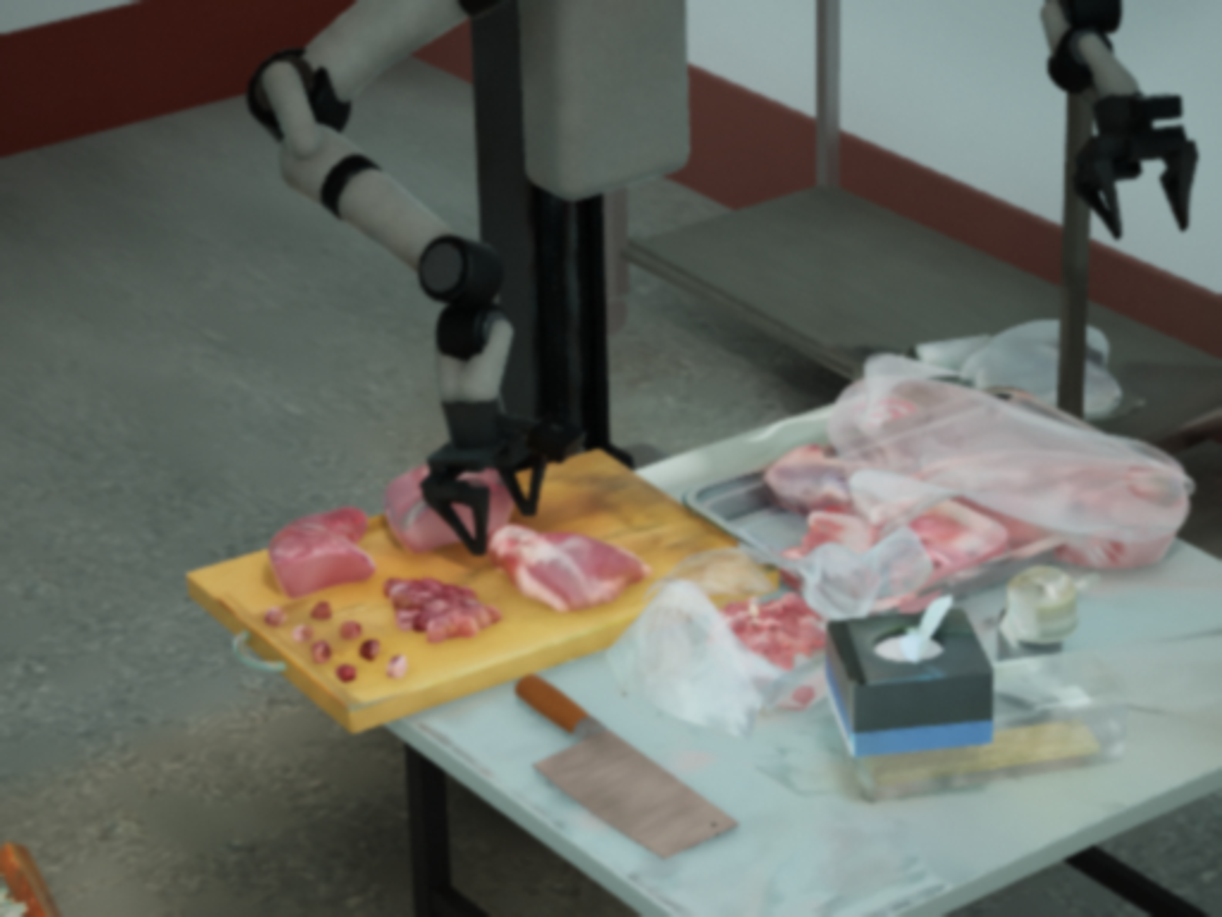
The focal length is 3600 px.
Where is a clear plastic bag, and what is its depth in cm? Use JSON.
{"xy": [1032, 485], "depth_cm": 340.6}
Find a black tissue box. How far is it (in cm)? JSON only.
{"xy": [917, 700], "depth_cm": 303.8}
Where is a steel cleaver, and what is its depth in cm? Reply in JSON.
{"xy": [595, 779], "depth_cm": 315.2}
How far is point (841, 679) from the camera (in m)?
3.070
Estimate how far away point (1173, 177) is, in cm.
368.9
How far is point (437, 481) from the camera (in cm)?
341.6
